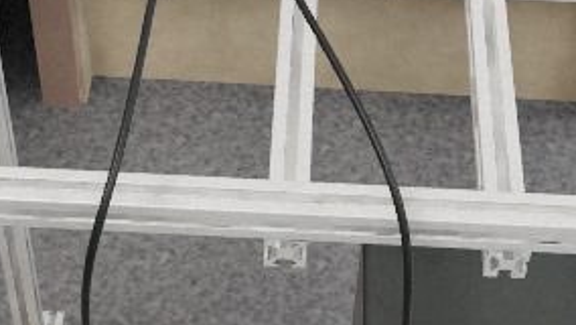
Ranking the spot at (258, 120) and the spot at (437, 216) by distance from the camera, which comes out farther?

The spot at (258, 120)

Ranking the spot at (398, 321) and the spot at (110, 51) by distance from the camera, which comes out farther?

The spot at (110, 51)

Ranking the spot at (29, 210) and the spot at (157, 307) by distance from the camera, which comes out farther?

The spot at (157, 307)

